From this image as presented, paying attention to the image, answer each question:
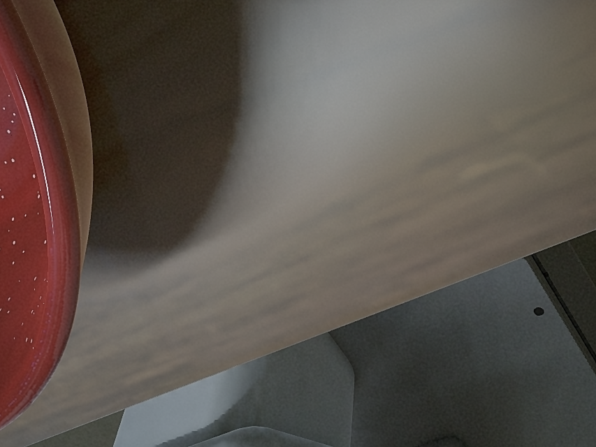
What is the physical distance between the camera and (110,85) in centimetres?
17.2

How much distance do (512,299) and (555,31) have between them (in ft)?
1.887

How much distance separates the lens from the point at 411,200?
0.528 feet

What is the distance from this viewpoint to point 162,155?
0.580 feet

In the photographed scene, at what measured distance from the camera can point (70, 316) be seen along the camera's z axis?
13.0 cm

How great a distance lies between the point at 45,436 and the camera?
24.6cm

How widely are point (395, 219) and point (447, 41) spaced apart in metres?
0.042

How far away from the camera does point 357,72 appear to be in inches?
5.96

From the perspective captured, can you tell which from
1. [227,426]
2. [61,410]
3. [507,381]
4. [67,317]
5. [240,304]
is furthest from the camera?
[507,381]

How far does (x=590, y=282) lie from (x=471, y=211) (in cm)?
71.4

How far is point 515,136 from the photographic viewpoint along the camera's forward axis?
0.482ft

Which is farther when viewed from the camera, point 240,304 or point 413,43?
point 240,304

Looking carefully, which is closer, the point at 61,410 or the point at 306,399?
the point at 61,410

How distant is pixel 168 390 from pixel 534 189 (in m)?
0.123

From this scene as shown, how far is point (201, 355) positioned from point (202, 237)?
39 mm

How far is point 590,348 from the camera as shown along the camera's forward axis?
70.4 centimetres

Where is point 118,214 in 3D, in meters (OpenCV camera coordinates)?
(-0.047, -0.002, 0.190)

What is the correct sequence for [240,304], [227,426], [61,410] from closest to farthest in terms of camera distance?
[240,304]
[61,410]
[227,426]

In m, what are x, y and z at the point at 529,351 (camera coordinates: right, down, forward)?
(0.225, 0.124, 0.699)

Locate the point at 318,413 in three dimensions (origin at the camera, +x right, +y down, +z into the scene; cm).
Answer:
(2.0, 18.4, 69.8)

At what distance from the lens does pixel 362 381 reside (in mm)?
784

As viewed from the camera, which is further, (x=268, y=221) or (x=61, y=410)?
(x=61, y=410)

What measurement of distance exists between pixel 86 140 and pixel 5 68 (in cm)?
2.9
